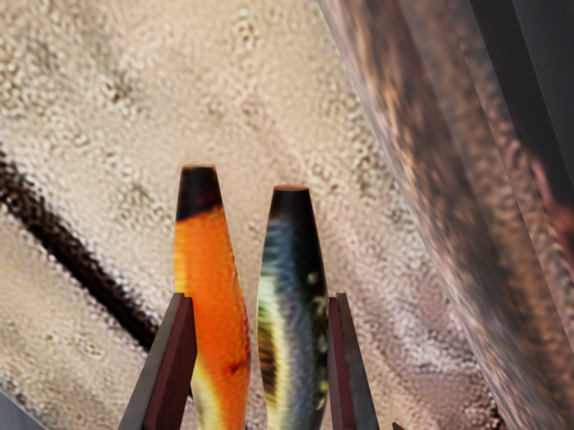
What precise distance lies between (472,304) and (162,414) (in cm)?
10.9

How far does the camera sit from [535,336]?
88mm

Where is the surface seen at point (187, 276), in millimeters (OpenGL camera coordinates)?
(-35, -21, -117)

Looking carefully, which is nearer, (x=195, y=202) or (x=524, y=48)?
(x=524, y=48)

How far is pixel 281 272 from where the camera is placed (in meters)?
0.11

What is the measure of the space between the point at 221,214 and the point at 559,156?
0.306 ft

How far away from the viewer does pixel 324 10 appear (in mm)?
124

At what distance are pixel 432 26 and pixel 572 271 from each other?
78mm

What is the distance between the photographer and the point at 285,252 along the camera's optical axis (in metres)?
0.11

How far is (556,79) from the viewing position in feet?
0.24

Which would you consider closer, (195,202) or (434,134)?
(434,134)

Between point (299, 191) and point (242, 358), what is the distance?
0.229 ft

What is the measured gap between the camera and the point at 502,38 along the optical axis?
0.08 meters

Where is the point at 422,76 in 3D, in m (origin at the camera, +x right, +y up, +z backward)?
(0.031, 0.031, -0.075)

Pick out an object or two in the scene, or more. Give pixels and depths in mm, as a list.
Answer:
- pliers (300, 302): 110 mm

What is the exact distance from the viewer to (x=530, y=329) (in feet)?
0.29

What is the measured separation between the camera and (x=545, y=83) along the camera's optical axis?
0.243ft
